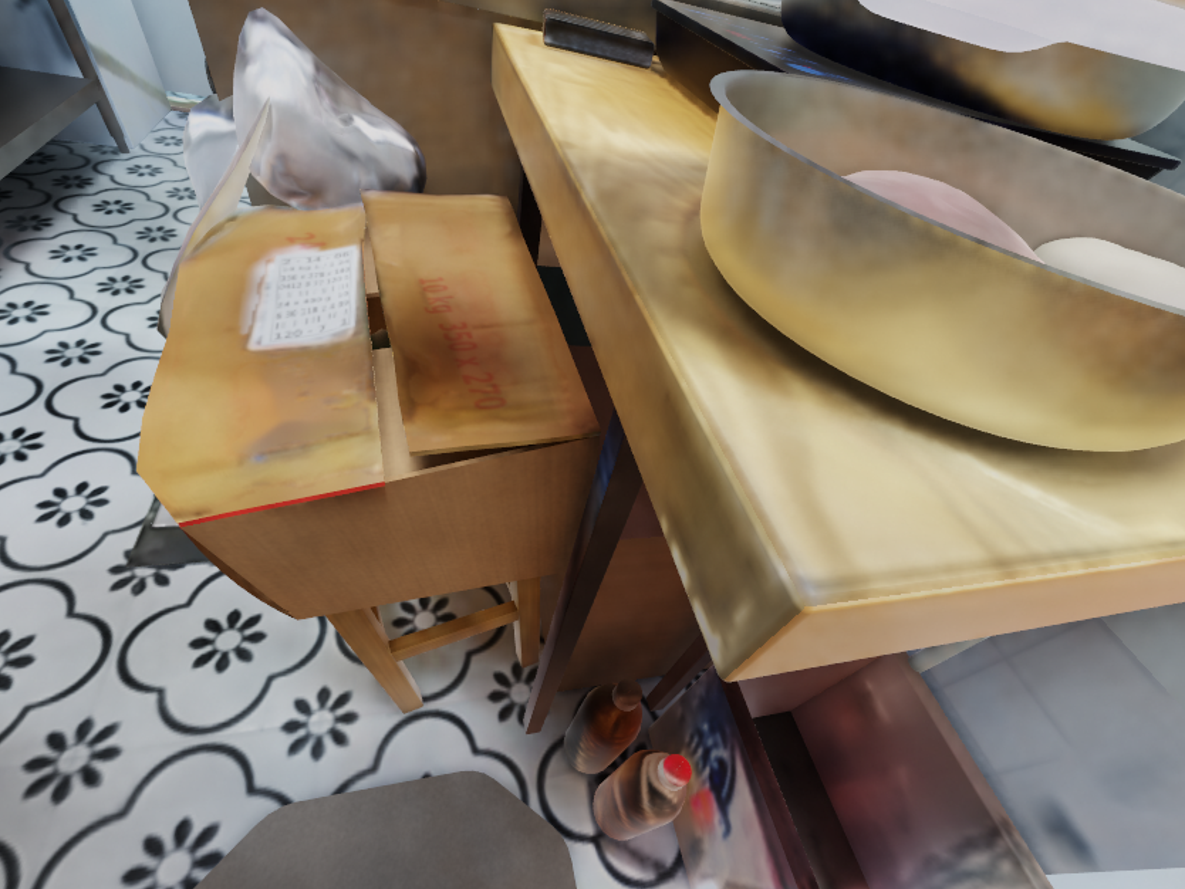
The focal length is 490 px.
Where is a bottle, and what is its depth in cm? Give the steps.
Location: (607, 707)
Endpoints: (578, 709), (633, 740)
Span in the image = √((633 - 578)² + (740 - 709)²) = 63 px
Physical span ≈ 8.2 cm
Depth = focal length × physical span / span in the image = 490 × 8.2 / 63 = 63.8 cm
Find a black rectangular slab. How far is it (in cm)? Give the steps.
Location: (590, 40)
Endpoints: (542, 26), (653, 52)
Span in the image = √((653 - 542)² + (52 - 26)²) = 114 px
Physical span ≈ 9.7 cm
Depth = focal length × physical span / span in the image = 490 × 9.7 / 114 = 41.7 cm
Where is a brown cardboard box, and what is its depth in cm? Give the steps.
Location: (345, 431)
Endpoints: (140, 437), (572, 359)
Span in the image = √((572 - 140)² + (437 - 359)²) = 439 px
Physical span ≈ 28.8 cm
Depth = focal length × physical span / span in the image = 490 × 28.8 / 439 = 32.1 cm
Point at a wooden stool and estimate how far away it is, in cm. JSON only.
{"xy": [361, 632], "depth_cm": 52.8}
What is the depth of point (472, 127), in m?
0.516
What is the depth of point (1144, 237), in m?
0.213
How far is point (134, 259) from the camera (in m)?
1.363
